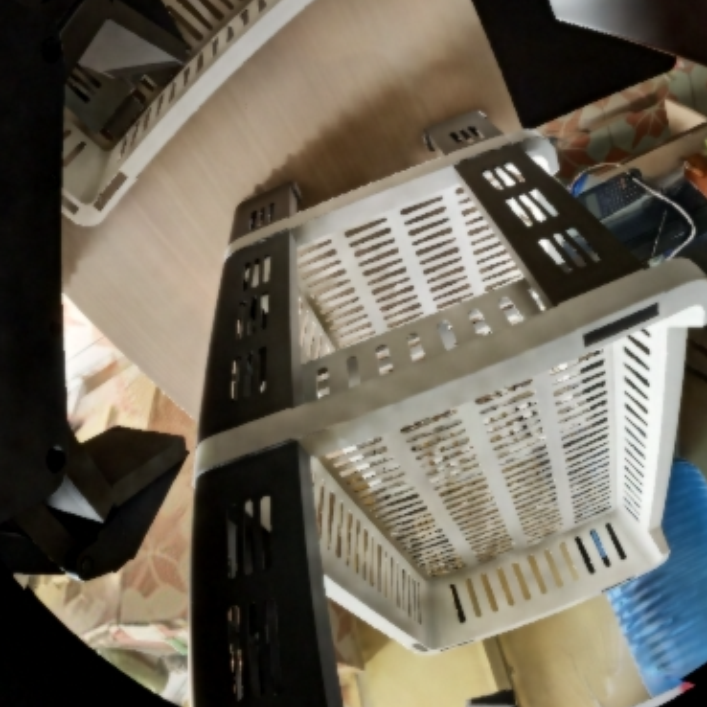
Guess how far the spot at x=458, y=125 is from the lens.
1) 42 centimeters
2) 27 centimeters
1) 42 centimeters
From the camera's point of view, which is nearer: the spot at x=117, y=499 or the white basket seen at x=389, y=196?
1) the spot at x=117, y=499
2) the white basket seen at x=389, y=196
1) the spot at x=117, y=499
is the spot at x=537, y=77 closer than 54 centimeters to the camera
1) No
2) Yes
1) No
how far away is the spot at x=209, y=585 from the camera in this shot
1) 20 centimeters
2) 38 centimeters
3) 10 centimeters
1) 20 centimeters
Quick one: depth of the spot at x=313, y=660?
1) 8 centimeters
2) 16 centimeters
2) 16 centimeters
